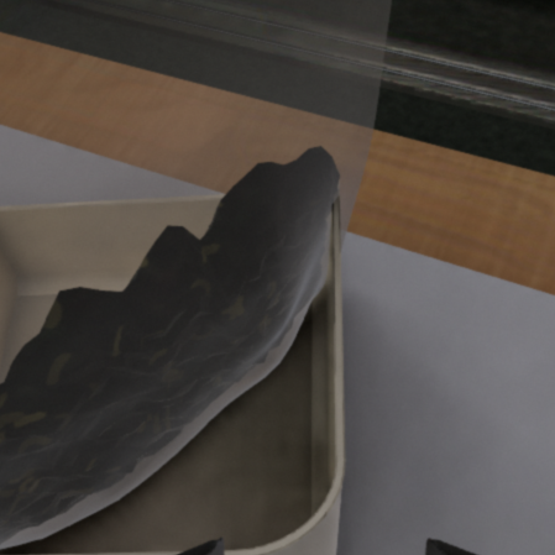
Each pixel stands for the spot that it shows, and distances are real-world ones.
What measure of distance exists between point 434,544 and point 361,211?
0.257 m

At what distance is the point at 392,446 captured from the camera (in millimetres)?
301

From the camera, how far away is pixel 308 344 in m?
0.324

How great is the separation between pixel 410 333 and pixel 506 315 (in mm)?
38

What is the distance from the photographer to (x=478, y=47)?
4.084ft

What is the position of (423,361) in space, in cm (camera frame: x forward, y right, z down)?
(31.7, 5.5, 3.2)

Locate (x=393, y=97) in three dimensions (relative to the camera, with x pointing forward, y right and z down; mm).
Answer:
(1211, 172, -266)

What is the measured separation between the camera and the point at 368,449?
30.2cm

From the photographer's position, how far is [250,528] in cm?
29.0

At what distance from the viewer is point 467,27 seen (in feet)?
4.169

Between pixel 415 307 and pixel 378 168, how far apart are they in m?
0.089

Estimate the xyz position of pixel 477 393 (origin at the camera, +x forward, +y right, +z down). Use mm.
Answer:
(307, 73, 42)

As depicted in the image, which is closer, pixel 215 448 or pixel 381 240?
pixel 215 448

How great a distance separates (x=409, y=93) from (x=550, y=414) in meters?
0.967

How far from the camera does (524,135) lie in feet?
3.750

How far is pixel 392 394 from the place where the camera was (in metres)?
0.311

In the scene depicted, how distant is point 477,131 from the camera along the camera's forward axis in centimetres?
115.7

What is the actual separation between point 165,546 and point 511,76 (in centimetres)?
103.8
